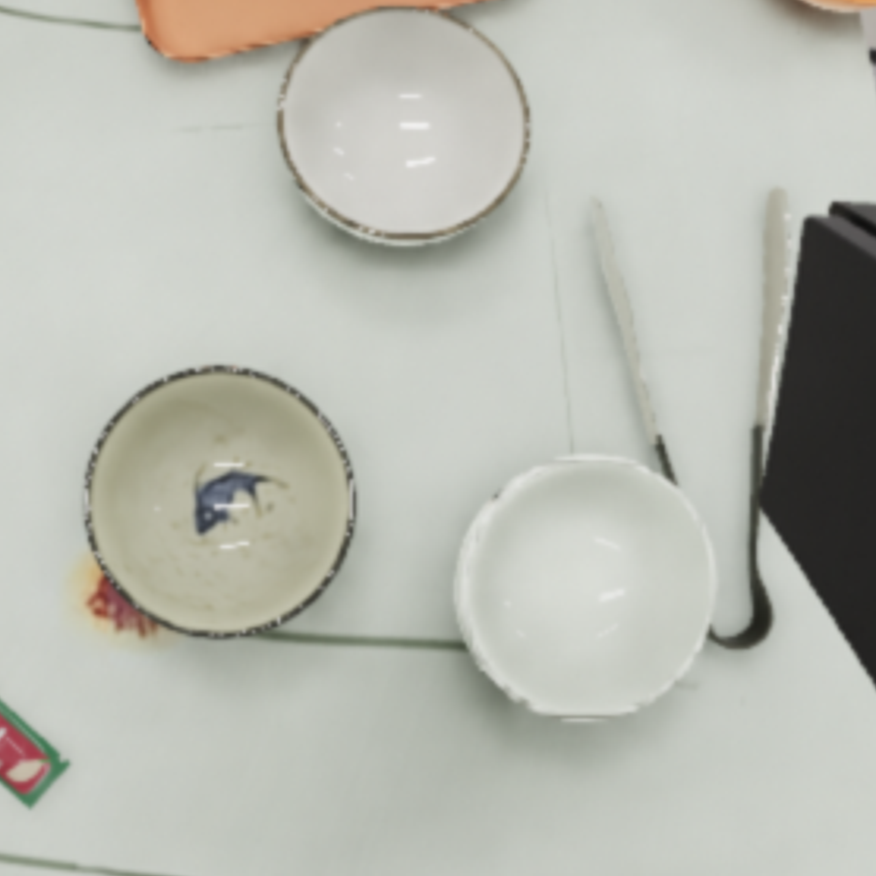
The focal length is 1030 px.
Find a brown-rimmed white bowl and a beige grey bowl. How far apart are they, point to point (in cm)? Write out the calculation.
Brown-rimmed white bowl: pixel (430, 121), depth ≈ 50.5 cm
Beige grey bowl: pixel (165, 505), depth ≈ 46.6 cm
Gap across the image ≈ 22.4 cm
Depth gap = 50.5 − 46.6 = 3.9 cm
Total distance = √(gap across the image² + depth gap²) = √(22.4² + 3.9²) = 22.7 cm
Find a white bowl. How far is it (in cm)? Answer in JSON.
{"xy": [584, 556], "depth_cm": 47.0}
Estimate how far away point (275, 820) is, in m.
0.450
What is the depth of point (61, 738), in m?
0.454
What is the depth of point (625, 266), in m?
0.506
